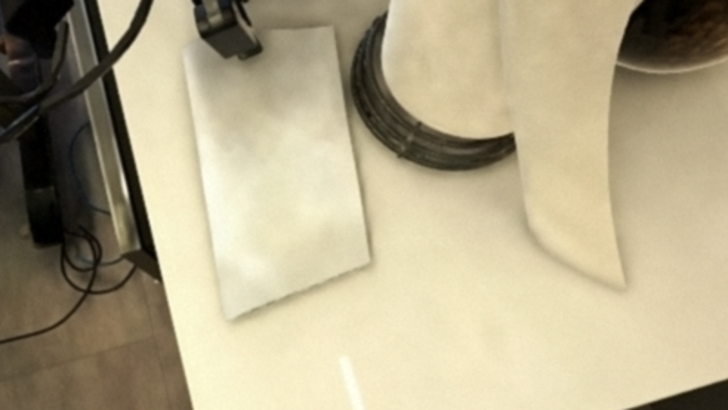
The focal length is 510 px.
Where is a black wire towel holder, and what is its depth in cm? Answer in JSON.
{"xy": [364, 52], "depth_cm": 43.6}
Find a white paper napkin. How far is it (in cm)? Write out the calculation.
Pixel: (304, 212)
Edge pixels: (202, 182), (353, 158)
Size in pixels = √((353 − 202)² + (182 − 158)²) = 153 px
True size ≈ 12.7 cm
Depth = focal length × true size / size in pixels = 510 × 12.7 / 153 = 42.3 cm
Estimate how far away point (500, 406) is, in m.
0.394
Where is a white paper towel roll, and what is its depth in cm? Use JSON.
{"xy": [539, 8], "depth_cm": 23.1}
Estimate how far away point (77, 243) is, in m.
1.315
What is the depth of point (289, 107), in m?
0.431
